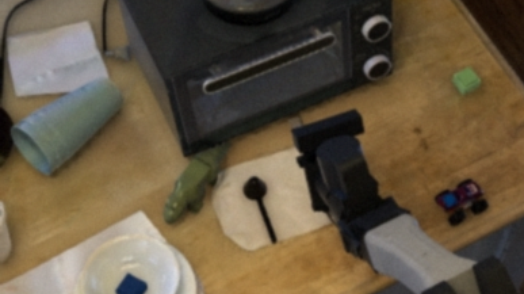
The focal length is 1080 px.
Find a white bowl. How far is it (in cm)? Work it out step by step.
Position in the image: (164, 274)
Opposite edges: (81, 279), (180, 279)
Apparent size = 180 − 81 = 99 px
Physical size ≈ 13.9 cm
Distance = focal length × physical size ÷ apparent size = 1080 × 13.9 ÷ 99 = 151.6 cm
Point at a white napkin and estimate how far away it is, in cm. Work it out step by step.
Position in the image: (44, 64)
Opposite edges: (11, 69), (98, 52)
Apparent size = √((98 − 11)² + (69 − 52)²) = 89 px
Physical size ≈ 14.1 cm
Distance = focal length × physical size ÷ apparent size = 1080 × 14.1 ÷ 89 = 171.1 cm
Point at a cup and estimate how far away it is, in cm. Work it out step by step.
Position in the image: (75, 129)
Opposite edges: (67, 94), (97, 131)
Apparent size = √((97 − 67)² + (131 − 94)²) = 48 px
Physical size ≈ 7.1 cm
Distance = focal length × physical size ÷ apparent size = 1080 × 7.1 ÷ 48 = 159.8 cm
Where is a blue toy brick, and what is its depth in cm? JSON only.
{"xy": [130, 283], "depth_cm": 153.2}
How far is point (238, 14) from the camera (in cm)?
151.0
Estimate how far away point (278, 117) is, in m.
1.67
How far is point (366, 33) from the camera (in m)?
1.60
